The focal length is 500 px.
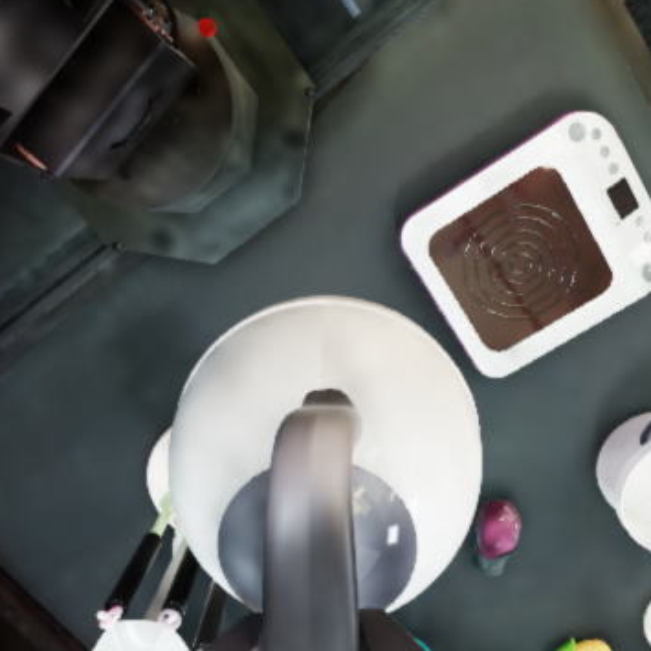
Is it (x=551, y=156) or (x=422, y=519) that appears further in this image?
(x=551, y=156)

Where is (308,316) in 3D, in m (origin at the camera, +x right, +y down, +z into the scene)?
(-0.005, -0.004, 0.178)

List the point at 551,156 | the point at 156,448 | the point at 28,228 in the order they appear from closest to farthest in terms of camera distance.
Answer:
the point at 551,156 < the point at 28,228 < the point at 156,448

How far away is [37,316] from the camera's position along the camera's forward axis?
1.469 feet

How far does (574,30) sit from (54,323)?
0.490 m

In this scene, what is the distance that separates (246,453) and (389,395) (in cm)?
4.6

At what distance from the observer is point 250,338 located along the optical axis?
17.6cm

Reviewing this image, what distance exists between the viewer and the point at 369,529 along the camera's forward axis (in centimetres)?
13.8

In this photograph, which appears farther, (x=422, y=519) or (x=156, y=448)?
(x=156, y=448)

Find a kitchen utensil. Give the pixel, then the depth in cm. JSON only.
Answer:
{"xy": [173, 600], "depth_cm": 30.1}

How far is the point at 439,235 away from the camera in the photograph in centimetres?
38.3

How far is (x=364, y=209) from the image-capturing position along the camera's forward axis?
0.414m

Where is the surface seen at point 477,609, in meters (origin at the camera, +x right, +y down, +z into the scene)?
(0.157, 0.288, 0.513)

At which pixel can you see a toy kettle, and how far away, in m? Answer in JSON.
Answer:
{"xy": [349, 380], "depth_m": 0.155}

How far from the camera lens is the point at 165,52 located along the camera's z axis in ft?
0.831

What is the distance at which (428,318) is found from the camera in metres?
0.436

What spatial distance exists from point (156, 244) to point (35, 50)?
0.190 metres

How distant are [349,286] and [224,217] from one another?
118 millimetres

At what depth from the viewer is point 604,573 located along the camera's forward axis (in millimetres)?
495

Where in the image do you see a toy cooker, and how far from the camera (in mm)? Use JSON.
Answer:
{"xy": [497, 279], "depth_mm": 390}
